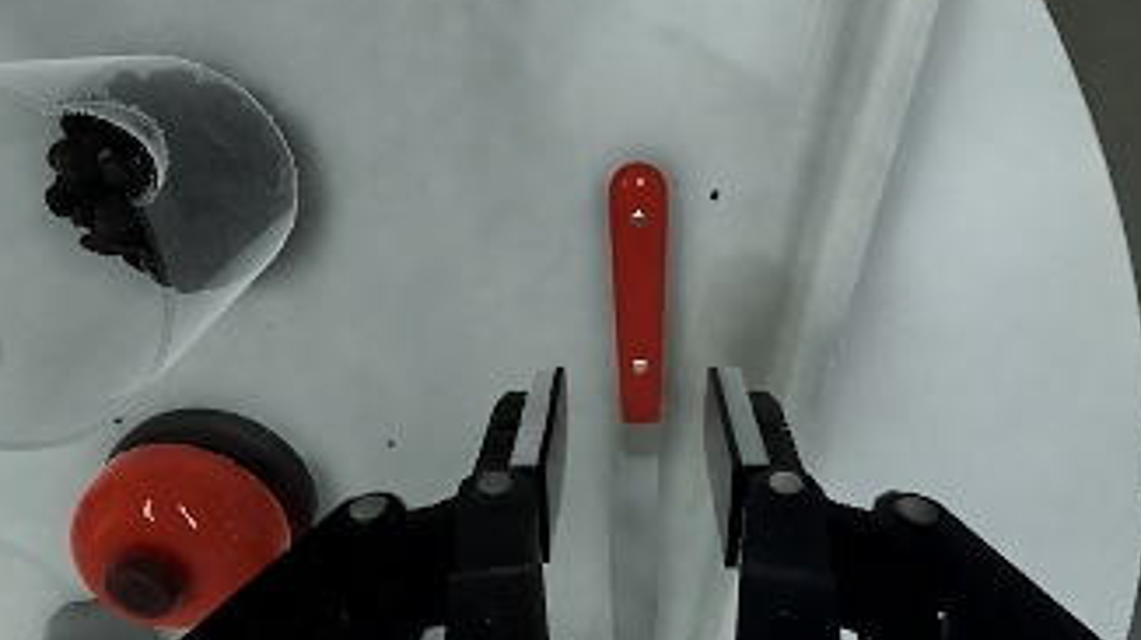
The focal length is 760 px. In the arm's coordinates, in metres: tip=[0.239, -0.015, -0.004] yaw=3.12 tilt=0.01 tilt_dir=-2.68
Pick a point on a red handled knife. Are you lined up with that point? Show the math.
Red handled knife: pixel (628, 197)
Going straight down, the gripper lands at: (633, 284)
Error right in the image ≈ -0.002 m
Error up in the image ≈ 0.028 m
Image right, in the arm's axes = (cos(yaw), sin(yaw)) = (cos(3.12), sin(3.12)) = (-1.000, 0.022)
Image up, in the arm's axes = (-sin(yaw), cos(yaw)) = (-0.022, -1.000)
Move = error right · image right + error up · image up = -0.002 · (-1.000, 0.022) + 0.028 · (-0.022, -1.000) = (0.001, -0.028) m
Goal = tip + move = (0.239, -0.015) + (0.001, -0.028) = (0.240, -0.043) m
Length of the move = √(0.001² + (-0.028)²) = 0.028 m
Lined up (within 0.02 m)? 0.028 ≥ 0.02, so no
